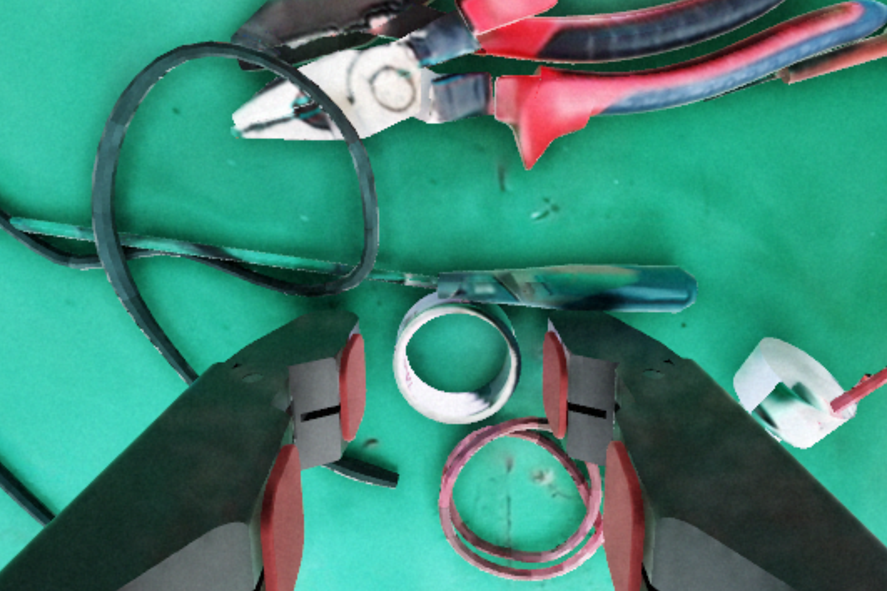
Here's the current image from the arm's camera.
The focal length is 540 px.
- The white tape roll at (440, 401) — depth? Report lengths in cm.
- 22.6 centimetres
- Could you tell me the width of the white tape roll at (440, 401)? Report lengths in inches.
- 2.0 inches
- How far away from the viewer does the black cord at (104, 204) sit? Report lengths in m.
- 0.202 metres
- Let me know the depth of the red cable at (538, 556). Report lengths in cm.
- 24.5 centimetres
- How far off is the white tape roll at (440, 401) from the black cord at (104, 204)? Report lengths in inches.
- 5.9 inches
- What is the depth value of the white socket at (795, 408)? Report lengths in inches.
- 7.6 inches
